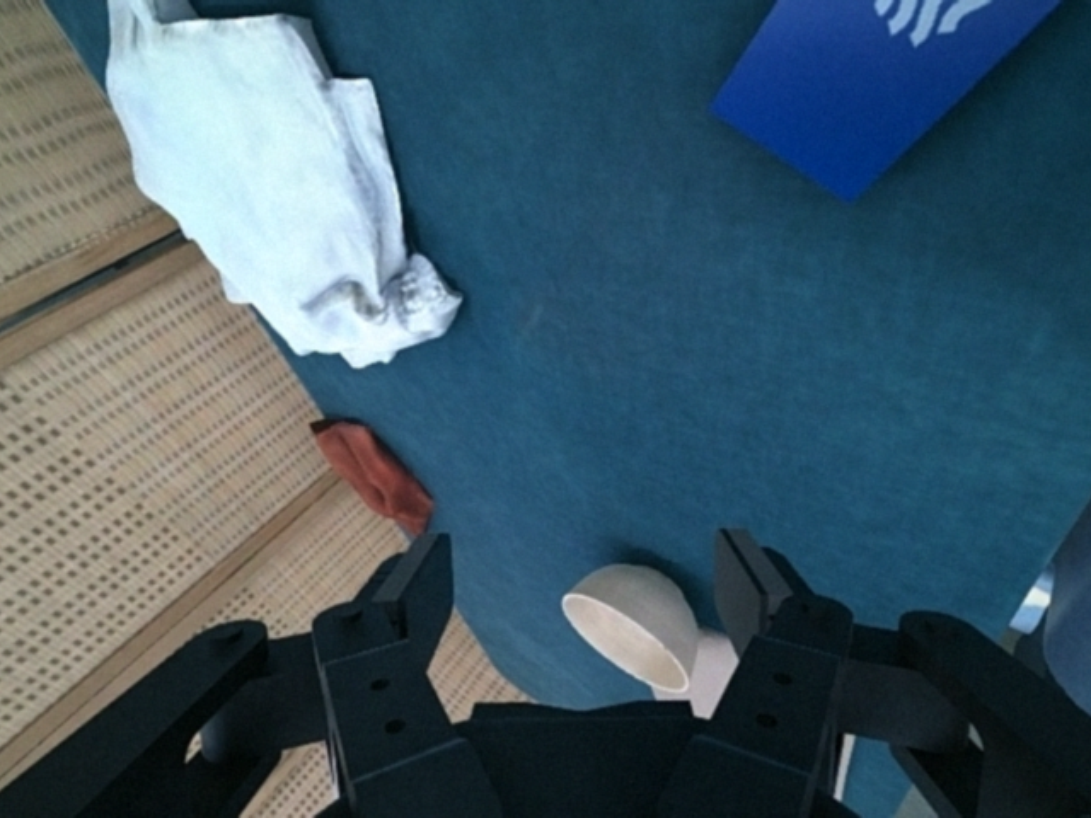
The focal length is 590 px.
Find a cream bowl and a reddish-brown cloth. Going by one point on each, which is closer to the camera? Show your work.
Cream bowl: pixel (621, 604), depth: about 43.0 cm
Reddish-brown cloth: pixel (386, 481), depth: about 66.7 cm
Compare the depths: 43.0 < 66.7
Answer: cream bowl
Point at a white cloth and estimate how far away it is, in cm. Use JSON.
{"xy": [285, 220], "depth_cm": 35.5}
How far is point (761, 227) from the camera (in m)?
0.23
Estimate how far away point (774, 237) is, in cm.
22.8
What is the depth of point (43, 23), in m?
0.68
